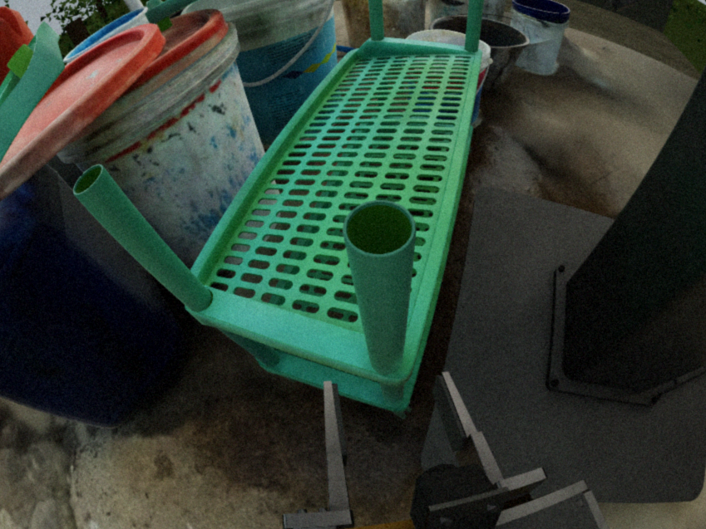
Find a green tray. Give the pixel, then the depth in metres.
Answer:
(11, 114), 0.128 metres

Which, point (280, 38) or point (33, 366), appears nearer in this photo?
point (33, 366)

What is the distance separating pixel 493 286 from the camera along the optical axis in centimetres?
47.6

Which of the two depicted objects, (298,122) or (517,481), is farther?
(298,122)

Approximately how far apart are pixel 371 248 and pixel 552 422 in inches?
15.76

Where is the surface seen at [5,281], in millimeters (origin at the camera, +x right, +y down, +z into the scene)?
(-340, 10, 215)

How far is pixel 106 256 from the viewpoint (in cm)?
39.6

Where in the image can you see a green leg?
(369, 224)

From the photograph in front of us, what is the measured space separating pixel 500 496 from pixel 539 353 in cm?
39.7

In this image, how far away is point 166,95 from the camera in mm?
305

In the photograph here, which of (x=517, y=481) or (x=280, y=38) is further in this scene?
(x=280, y=38)

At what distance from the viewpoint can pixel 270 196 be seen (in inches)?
15.02

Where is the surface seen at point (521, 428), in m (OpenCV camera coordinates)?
(0.215, 0.209, 0.368)

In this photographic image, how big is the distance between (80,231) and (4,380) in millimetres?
214

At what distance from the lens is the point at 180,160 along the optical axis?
38.6 cm

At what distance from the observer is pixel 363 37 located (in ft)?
3.030

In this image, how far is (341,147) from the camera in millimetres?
400

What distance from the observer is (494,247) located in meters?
0.510

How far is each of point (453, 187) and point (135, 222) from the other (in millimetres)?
269
